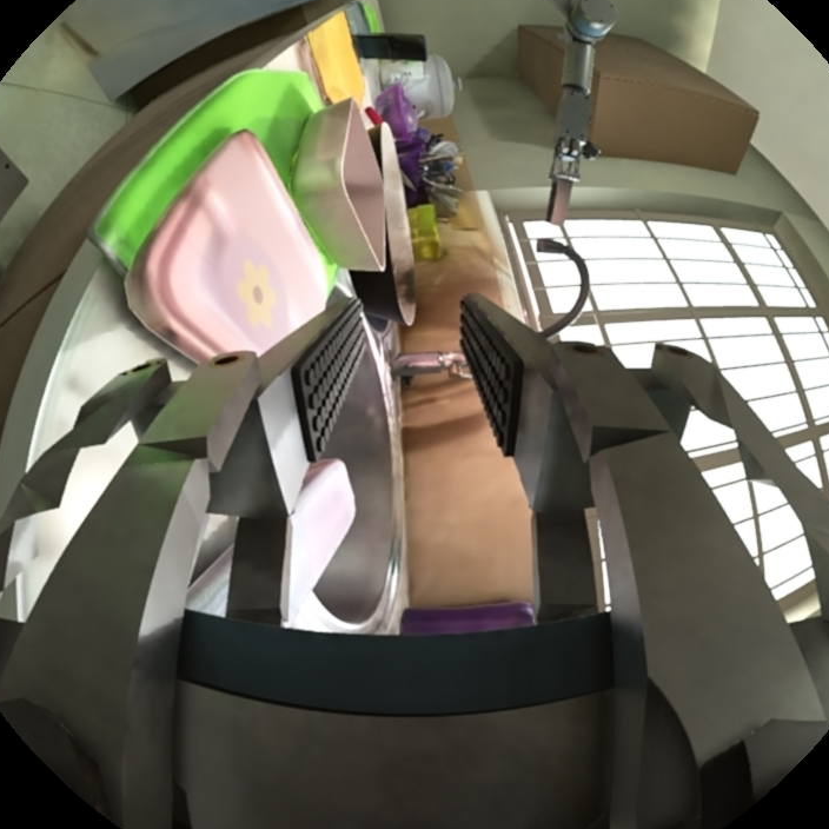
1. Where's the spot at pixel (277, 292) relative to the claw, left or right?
left
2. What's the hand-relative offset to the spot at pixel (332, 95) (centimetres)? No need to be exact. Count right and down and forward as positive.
-10, -23, 34
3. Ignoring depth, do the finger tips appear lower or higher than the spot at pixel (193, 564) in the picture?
higher
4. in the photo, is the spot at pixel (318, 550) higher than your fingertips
no
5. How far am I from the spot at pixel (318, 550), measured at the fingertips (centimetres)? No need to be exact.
14
